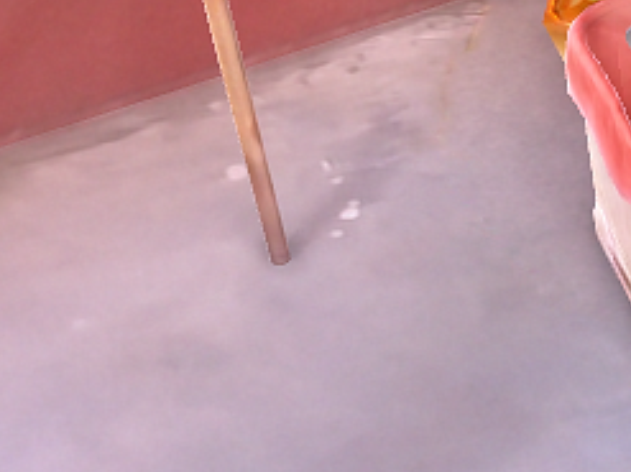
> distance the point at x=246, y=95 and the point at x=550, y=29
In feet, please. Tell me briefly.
Roughly 0.8 ft.
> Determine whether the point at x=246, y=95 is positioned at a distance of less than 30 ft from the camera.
Yes.
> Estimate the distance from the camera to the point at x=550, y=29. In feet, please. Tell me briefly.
13.8 ft.
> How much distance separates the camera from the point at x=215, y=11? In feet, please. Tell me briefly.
That's 13.4 ft.
